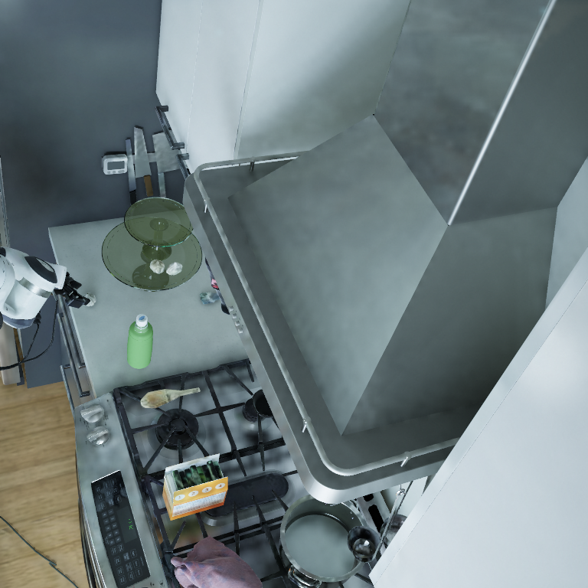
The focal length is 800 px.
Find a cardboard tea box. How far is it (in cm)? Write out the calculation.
Location: (181, 507)
Edges: (163, 500), (225, 497)
Span in pixels = √((225 − 163)² + (500 − 497)²) = 62 px
Physical span ≈ 15.4 cm
Distance from the camera = focal length × physical span / span in pixels = 800 × 15.4 / 62 = 198.7 cm
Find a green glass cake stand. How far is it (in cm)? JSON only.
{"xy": [174, 224], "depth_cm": 239.2}
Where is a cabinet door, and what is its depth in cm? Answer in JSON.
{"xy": [230, 73], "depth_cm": 172.5}
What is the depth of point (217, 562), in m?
1.874
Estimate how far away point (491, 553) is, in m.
1.119
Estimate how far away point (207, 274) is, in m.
2.591
